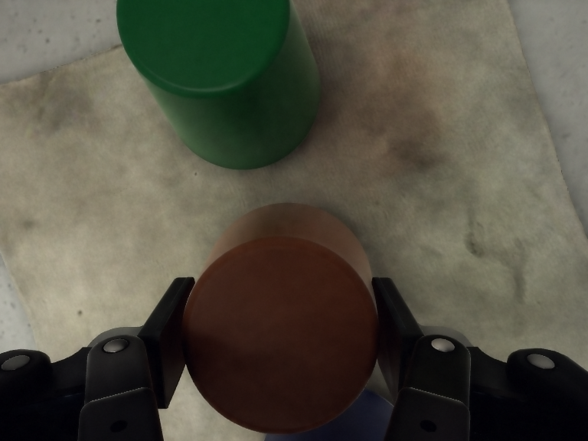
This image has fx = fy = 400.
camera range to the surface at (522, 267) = 20 cm
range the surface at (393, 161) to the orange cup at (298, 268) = 12 cm
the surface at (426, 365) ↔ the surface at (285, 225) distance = 6 cm
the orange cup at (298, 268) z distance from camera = 11 cm
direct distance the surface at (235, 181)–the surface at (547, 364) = 15 cm
